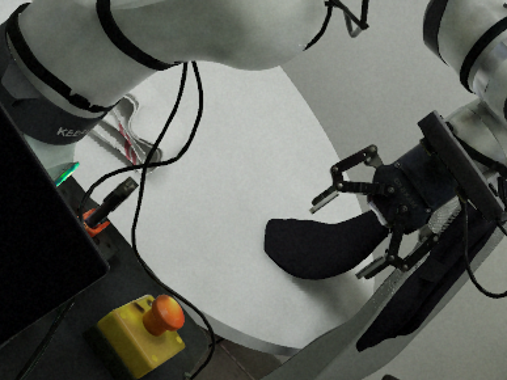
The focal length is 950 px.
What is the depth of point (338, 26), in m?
2.196
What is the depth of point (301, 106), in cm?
198.2
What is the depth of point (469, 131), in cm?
105.1
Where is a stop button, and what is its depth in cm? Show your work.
Location: (130, 342)
Endpoints: (101, 361), (180, 308)
Size in the image = √((180 − 101)² + (361 − 308)²) = 95 px
Real size ≈ 9.9 cm
Depth = focal length × real size ÷ size in the image = 950 × 9.9 ÷ 95 = 99.0 cm
